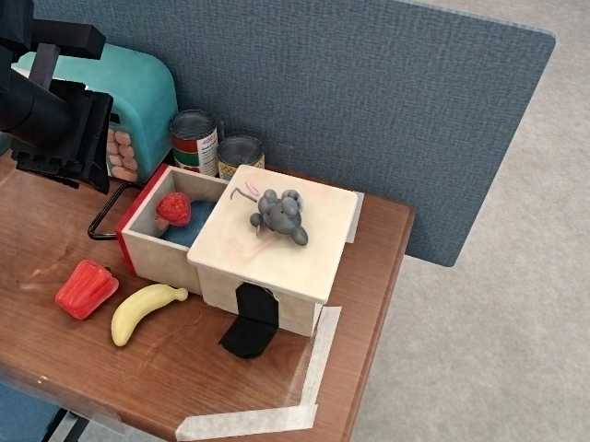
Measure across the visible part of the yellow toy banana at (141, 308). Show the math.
True size: about 8.2 cm
Endpoints: (111, 332), (171, 287)
Size in the image = sqrt((171 - 111)^2 + (332 - 287)^2) = 75 px
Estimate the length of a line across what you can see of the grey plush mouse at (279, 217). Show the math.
True size: about 5.7 cm
Endpoints: (250, 217), (301, 217)
Size in the image = 301 - 250 = 51 px
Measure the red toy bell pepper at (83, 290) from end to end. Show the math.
True size: about 6.7 cm
Endpoints: (64, 310), (107, 267)
Size in the image = sqrt((107 - 64)^2 + (310 - 267)^2) = 61 px
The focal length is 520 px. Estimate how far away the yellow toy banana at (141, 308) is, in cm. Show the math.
Distance = focal length * true size / size in the image = 520 * 8.2 / 75 = 56.9 cm
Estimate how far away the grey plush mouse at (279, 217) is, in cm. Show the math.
Distance = focal length * true size / size in the image = 520 * 5.7 / 51 = 58.1 cm
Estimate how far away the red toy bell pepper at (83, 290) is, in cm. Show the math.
Distance = focal length * true size / size in the image = 520 * 6.7 / 61 = 57.1 cm
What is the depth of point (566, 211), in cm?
165.0
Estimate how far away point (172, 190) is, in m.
0.663
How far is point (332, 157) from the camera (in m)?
0.727
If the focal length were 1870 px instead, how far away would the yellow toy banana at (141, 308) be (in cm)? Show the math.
Distance = focal length * true size / size in the image = 1870 * 8.2 / 75 = 204.5 cm
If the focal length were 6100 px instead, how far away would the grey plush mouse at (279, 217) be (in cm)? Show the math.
Distance = focal length * true size / size in the image = 6100 * 5.7 / 51 = 681.8 cm
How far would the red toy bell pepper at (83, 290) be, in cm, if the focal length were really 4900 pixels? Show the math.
Distance = focal length * true size / size in the image = 4900 * 6.7 / 61 = 538.2 cm
